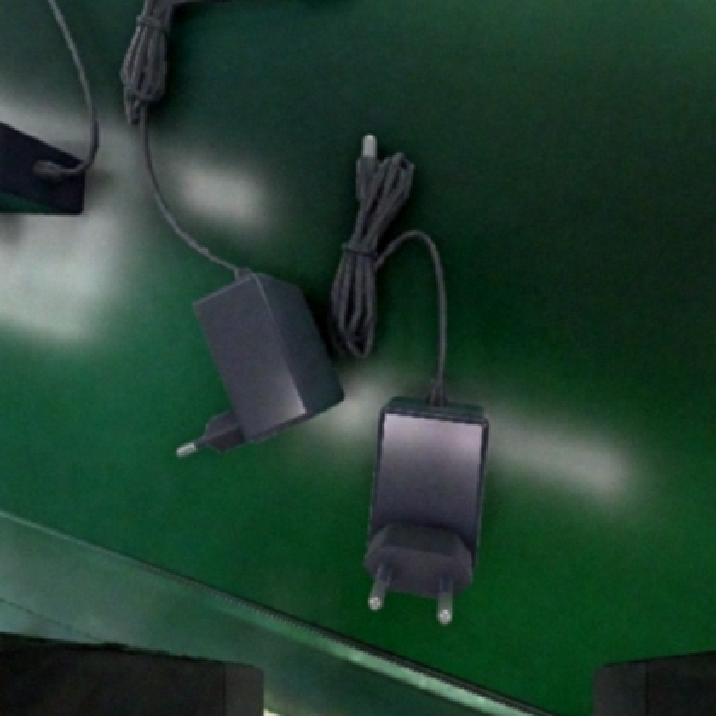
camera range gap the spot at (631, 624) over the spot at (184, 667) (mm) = 96
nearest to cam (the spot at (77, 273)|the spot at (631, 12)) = spot at (631, 12)
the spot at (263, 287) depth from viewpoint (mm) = 136
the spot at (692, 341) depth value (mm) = 131
